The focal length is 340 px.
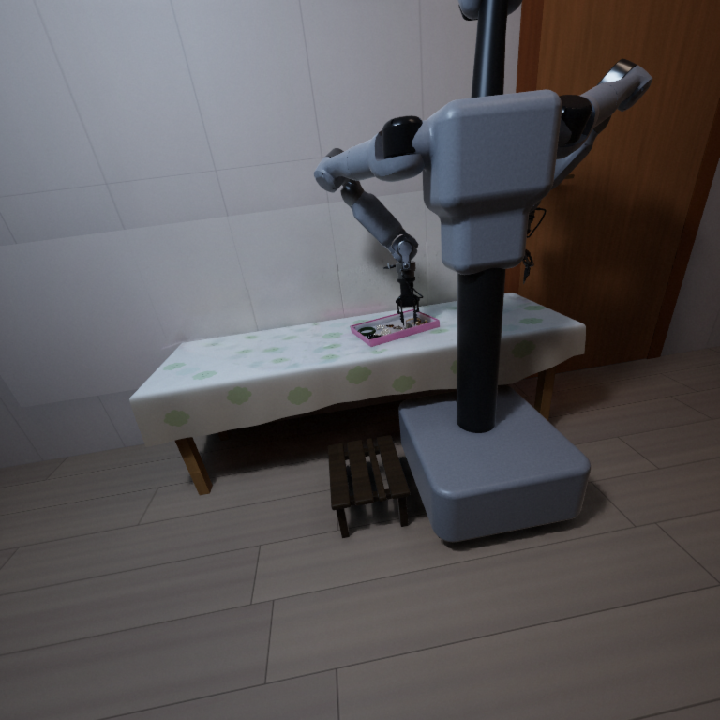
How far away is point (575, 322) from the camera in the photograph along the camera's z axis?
48.64 inches

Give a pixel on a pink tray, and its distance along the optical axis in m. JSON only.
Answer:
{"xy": [402, 333], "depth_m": 1.290}

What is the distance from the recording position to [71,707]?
815 mm

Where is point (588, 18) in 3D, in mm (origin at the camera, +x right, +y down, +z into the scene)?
(843, -1262, 1242)

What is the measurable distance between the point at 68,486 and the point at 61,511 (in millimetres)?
171

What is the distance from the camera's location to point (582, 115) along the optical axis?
78.4 cm

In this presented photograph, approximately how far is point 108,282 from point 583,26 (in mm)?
2110

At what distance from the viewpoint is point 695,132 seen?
1.454 metres

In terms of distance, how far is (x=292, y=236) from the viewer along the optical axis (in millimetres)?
1432

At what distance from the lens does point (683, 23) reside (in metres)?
1.286

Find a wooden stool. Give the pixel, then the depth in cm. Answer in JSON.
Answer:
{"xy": [357, 476], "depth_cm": 113.3}

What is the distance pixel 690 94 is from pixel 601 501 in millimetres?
1688

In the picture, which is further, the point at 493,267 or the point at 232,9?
the point at 232,9

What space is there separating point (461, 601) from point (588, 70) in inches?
76.03

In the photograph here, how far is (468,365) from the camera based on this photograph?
1042 millimetres

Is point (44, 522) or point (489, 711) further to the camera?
point (44, 522)

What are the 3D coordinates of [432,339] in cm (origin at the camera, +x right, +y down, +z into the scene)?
(27.0, -7.5, 125.0)

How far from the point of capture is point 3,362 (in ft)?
4.928

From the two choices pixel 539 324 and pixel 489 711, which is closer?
pixel 489 711
